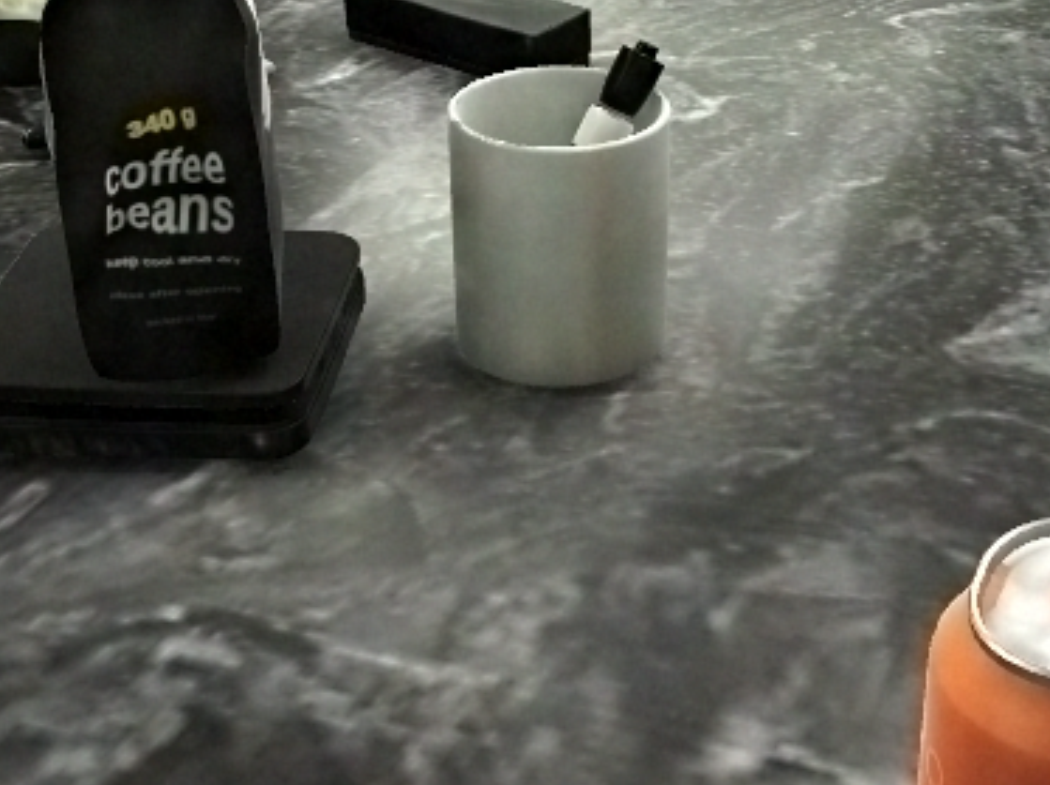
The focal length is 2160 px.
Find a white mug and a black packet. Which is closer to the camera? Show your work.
White mug: pixel (572, 305), depth ≈ 77.5 cm
Black packet: pixel (195, 122), depth ≈ 70.5 cm
Compare the depths: 70.5 < 77.5
Closer: black packet
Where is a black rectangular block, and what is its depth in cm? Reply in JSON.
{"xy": [448, 12], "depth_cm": 106.7}
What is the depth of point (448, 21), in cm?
106.7
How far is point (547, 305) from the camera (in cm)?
77.4
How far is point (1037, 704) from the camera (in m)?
0.39
